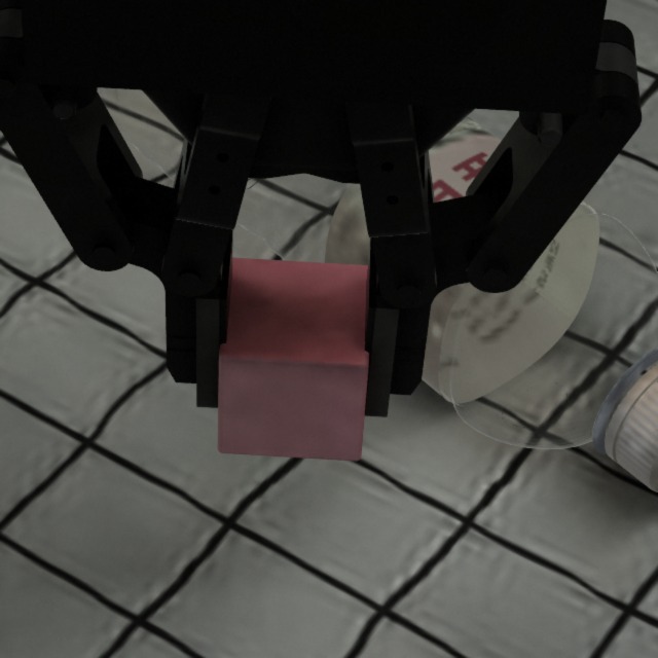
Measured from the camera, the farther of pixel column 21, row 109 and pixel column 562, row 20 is pixel column 21, row 109.
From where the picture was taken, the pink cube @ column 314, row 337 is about 50.4 centimeters away.
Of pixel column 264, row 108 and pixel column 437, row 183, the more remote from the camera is pixel column 437, row 183.
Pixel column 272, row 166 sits 46.5 centimeters from the camera.
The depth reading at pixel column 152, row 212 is 48.6 centimeters.
